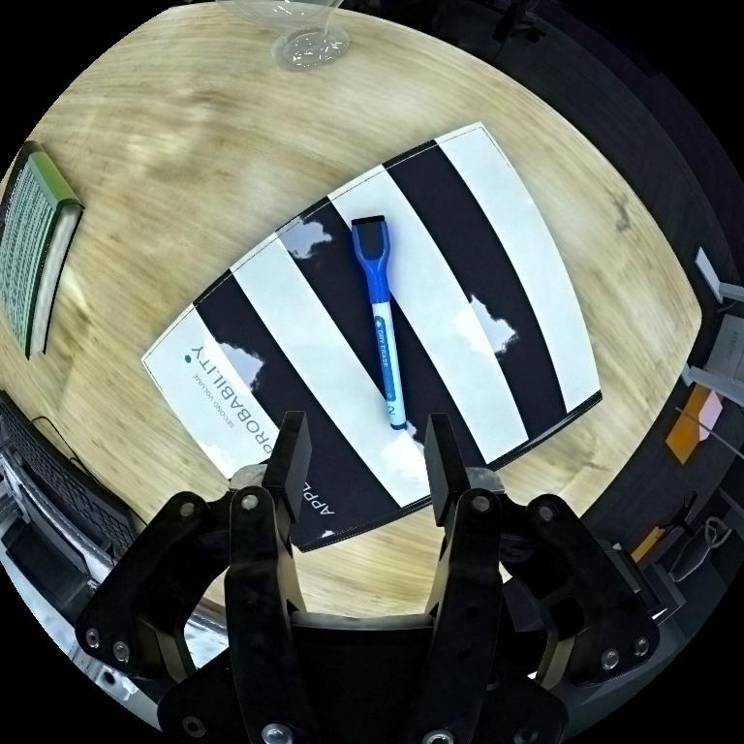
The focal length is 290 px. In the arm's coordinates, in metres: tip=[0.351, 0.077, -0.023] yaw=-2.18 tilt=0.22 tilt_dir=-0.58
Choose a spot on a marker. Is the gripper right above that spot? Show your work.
Marker: pixel (378, 310)
Going straight down, the gripper lands at: (369, 378)
Offset right in the picture: about 0.004 m
Offset up in the picture: about 0.041 m
Picture right, in the arm's axes = (cos(yaw), sin(yaw)) = (cos(-2.18), sin(-2.18)) = (-0.572, -0.820)
Picture up, in the arm's axes = (-sin(yaw), cos(yaw)) = (0.820, -0.572)
Move = offset right * picture right + offset up * picture up = 0.004 * (-0.572, -0.820) + 0.041 * (0.820, -0.572) = (0.031, -0.027) m
Goal = tip + move = (0.351, 0.077) + (0.031, -0.027) = (0.382, 0.050) m
Length of the move = sqrt(0.031^2 + (-0.027)^2) = 0.041 m
Lined up (within 0.02 m)? 0.041 >= 0.02, so no
